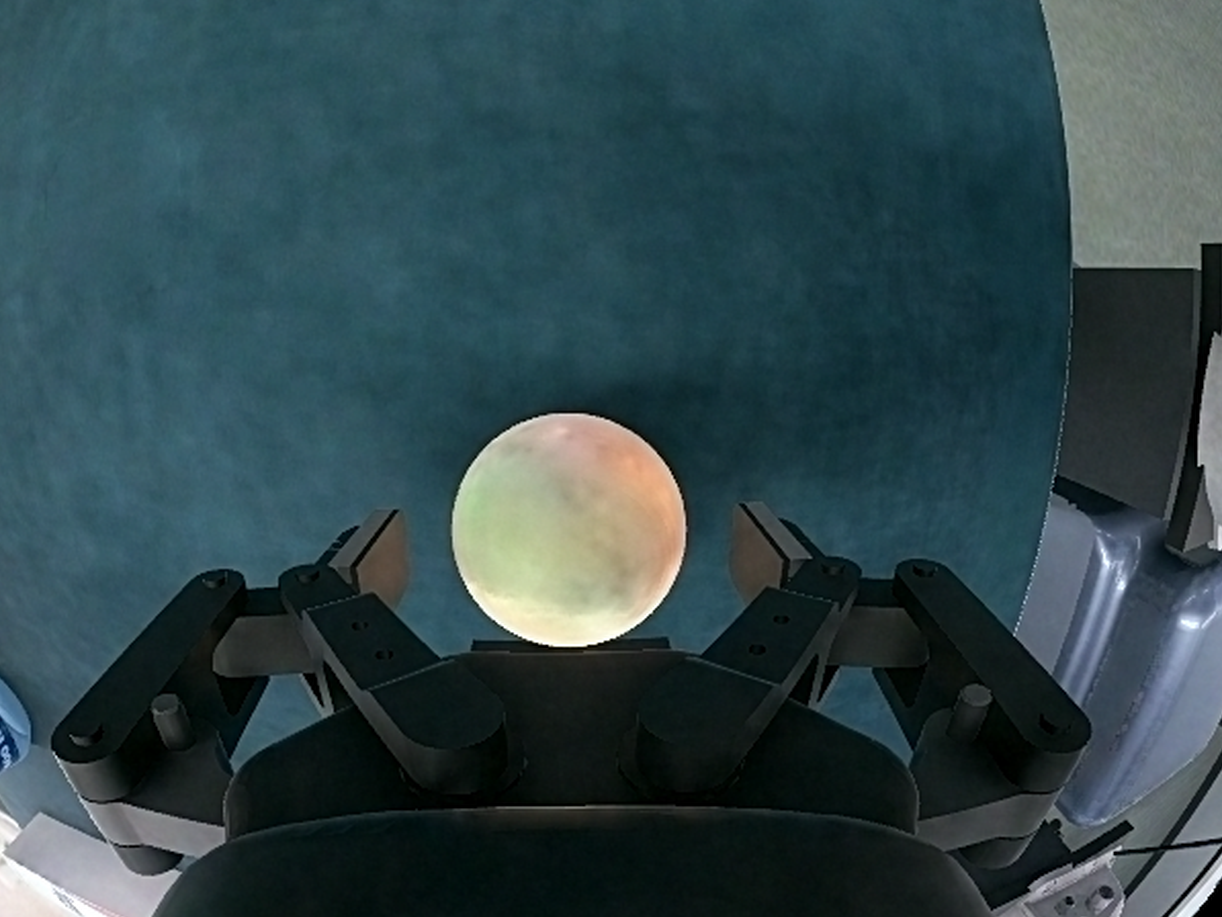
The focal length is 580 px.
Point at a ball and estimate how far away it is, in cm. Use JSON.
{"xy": [611, 535], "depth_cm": 12.5}
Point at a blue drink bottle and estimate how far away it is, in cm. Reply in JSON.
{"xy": [1, 735], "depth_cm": 18.9}
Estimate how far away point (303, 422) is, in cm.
18.5
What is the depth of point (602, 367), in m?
0.180
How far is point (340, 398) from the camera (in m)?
0.184
